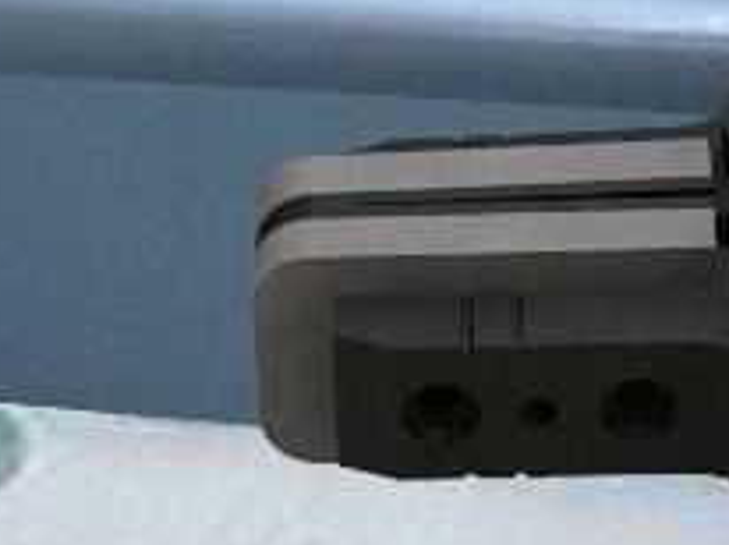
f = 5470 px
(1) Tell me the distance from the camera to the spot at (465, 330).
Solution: I'd estimate 0.440 metres.
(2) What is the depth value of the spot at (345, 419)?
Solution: I'd say 0.445 metres.
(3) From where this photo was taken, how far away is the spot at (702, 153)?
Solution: Somewhere near 0.450 metres.
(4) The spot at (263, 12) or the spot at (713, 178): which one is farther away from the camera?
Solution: I think the spot at (263, 12).
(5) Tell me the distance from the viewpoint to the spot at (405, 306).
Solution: Roughly 0.442 metres.
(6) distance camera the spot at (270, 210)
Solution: Looks like 0.448 metres.
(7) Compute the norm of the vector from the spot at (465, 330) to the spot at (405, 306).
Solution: Roughly 0.006 metres in a straight line.
